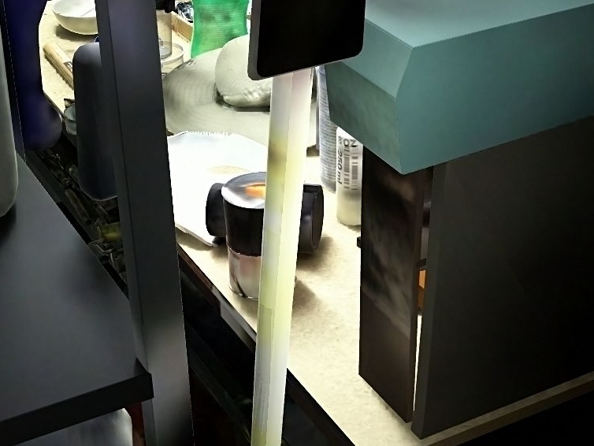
Q: What is the depth value of the point at (503, 57)? Roughly is fine.
A: 1.0 m
Q: what depth is the point at (27, 175) at
Roughly is fine.
A: 1.2 m
Q: How far from the camera would you say the point at (358, 328) is? Roughly is fine.
A: 1.4 m
Q: Compare the depth of the point at (205, 83) and the point at (489, 155). Which is farther?
A: the point at (205, 83)
Q: Let me know the depth of the point at (307, 406). Roughly is fine.
A: 1.3 m
